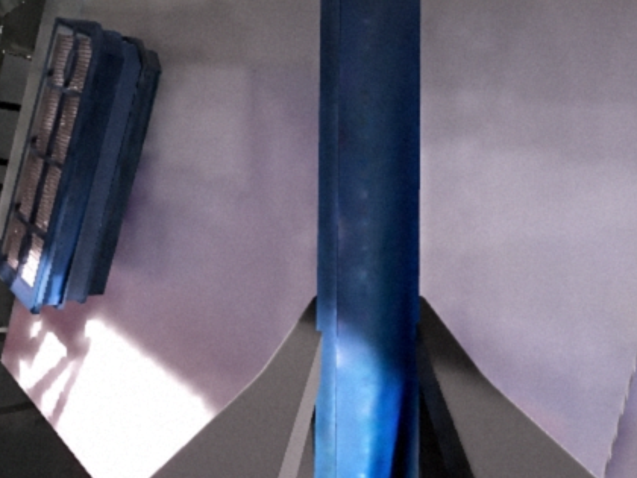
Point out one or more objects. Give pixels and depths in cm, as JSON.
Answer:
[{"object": "blue filter", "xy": [131, 160], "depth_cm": 37.5}]

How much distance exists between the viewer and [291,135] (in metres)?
0.277

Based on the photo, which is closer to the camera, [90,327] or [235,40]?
[235,40]

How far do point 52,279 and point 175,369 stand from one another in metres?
0.111

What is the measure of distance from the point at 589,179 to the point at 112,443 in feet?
1.191

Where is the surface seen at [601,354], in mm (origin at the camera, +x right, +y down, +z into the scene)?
(103, 42, 173)

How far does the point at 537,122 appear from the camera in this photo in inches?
7.43

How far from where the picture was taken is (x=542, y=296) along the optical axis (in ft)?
0.612

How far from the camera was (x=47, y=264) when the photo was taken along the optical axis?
1.130 feet

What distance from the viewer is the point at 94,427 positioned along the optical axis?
15.48 inches

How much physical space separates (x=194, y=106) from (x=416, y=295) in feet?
0.945

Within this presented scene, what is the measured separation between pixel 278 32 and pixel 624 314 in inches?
9.33

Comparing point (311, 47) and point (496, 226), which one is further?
point (311, 47)

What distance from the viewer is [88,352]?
0.407 m

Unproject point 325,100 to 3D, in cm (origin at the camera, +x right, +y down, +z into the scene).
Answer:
(0.1, -2.5, 8.6)

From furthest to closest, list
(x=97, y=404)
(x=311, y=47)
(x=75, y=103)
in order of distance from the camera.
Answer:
(x=97, y=404)
(x=75, y=103)
(x=311, y=47)

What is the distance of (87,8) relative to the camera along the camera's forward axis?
45.7 centimetres

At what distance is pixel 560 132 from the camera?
18.3cm
